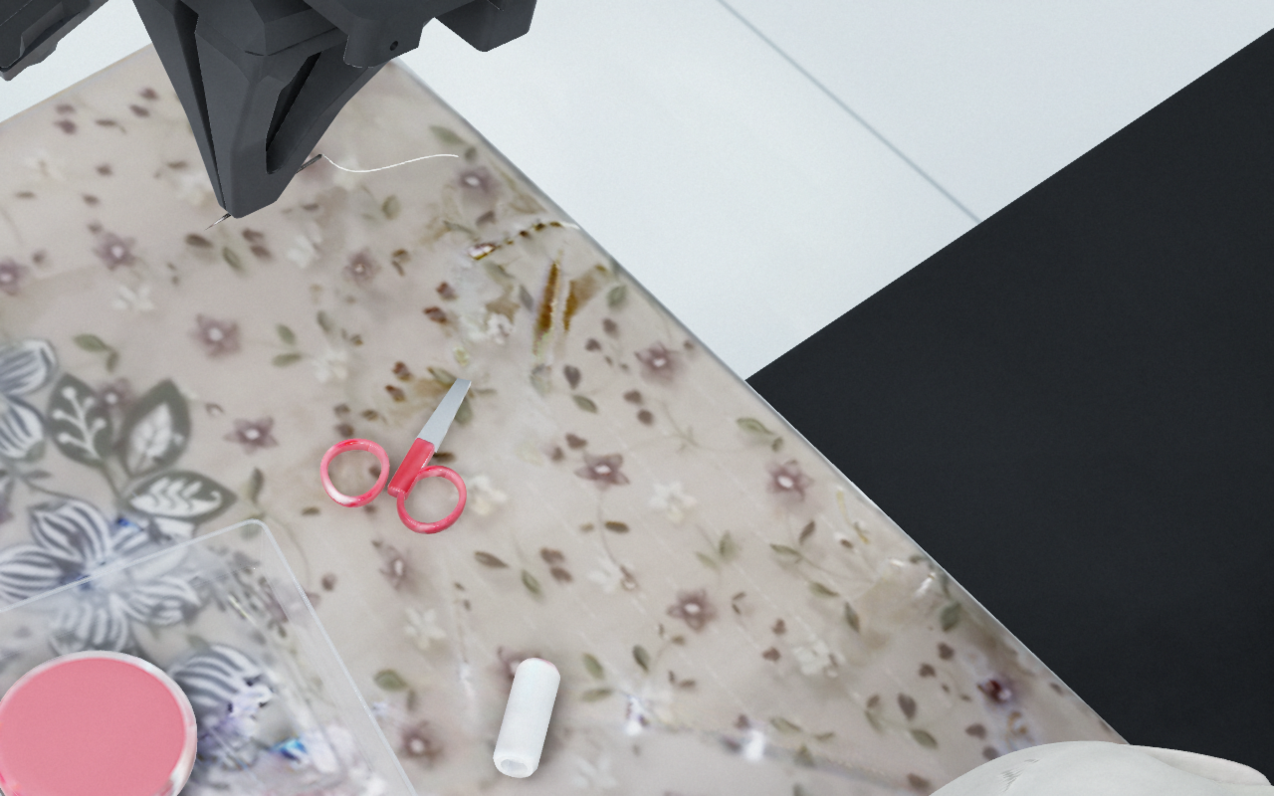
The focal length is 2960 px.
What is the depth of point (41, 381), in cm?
75.7
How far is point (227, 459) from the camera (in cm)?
74.9
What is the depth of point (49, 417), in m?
0.751
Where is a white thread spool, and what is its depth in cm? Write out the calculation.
Location: (532, 722)
Endpoints: (511, 776), (542, 658)
Apparent size = sqrt((542 - 511)**2 + (776 - 658)**2) = 122 px
True size ~ 3.0 cm
Depth = focal length * true size / apparent size = 2960 * 3.0 / 122 = 72.8 cm
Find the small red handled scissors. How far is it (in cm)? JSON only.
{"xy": [454, 398], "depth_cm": 76.5}
